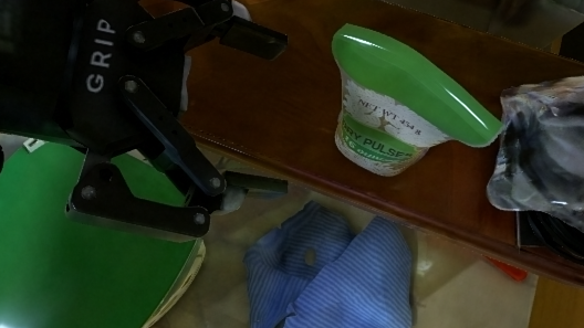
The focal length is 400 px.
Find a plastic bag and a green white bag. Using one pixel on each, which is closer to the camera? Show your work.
Plastic bag: at (544, 155), depth ≈ 40.7 cm
Green white bag: at (389, 129), depth ≈ 32.9 cm
Comparison: 32.9 < 40.7
Answer: green white bag
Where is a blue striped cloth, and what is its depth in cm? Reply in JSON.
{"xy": [356, 279], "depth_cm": 53.6}
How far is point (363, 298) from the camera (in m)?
0.536
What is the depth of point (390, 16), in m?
0.535
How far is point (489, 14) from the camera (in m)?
1.208
